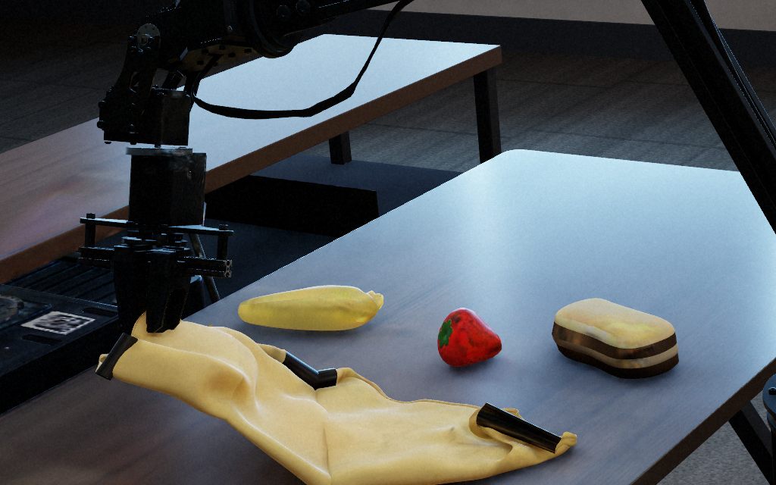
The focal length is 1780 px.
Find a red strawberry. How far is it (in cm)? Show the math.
Position in the image: (477, 339)
Edge pixels: (445, 362), (485, 322)
Size in pixels = √((485 − 445)² + (362 − 322)²) = 57 px
True size ≈ 3.8 cm
Depth = focal length × true size ÷ size in pixels = 1780 × 3.8 ÷ 57 = 118.7 cm
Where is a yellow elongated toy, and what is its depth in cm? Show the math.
Position in the image: (347, 312)
Edge pixels: (238, 307), (381, 307)
Size in pixels = 381 − 238 = 143 px
True size ≈ 10.7 cm
Depth = focal length × true size ÷ size in pixels = 1780 × 10.7 ÷ 143 = 133.2 cm
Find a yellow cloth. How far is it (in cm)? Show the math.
Position in the image: (306, 436)
Edge pixels: (99, 358), (503, 472)
Size in pixels = √((503 − 99)² + (472 − 358)²) = 420 px
True size ≈ 24.1 cm
Depth = focal length × true size ÷ size in pixels = 1780 × 24.1 ÷ 420 = 102.1 cm
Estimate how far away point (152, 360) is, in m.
1.00
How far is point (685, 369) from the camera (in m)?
1.17
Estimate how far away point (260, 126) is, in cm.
146.2
